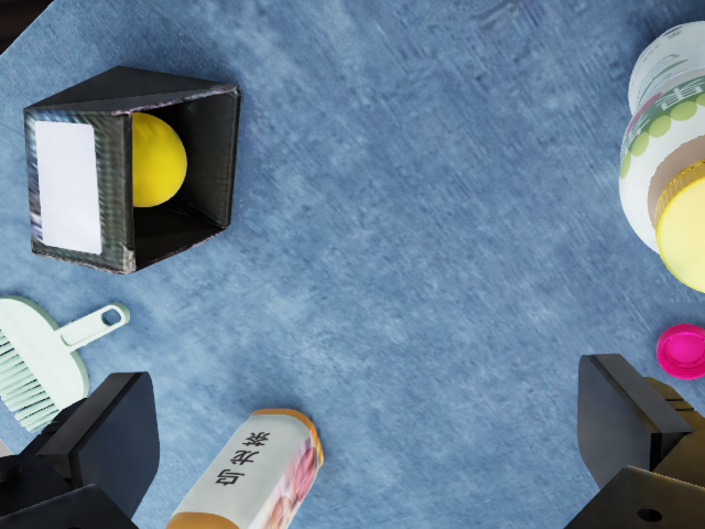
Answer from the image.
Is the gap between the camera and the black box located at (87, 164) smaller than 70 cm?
Yes.

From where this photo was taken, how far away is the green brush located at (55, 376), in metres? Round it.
About 0.65 m.

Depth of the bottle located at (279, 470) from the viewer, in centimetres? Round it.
About 52 cm.

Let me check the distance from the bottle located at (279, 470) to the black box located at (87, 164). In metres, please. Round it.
About 0.25 m.

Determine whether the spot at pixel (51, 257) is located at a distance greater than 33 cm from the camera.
Yes.

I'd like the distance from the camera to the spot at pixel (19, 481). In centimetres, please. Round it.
About 10 cm.

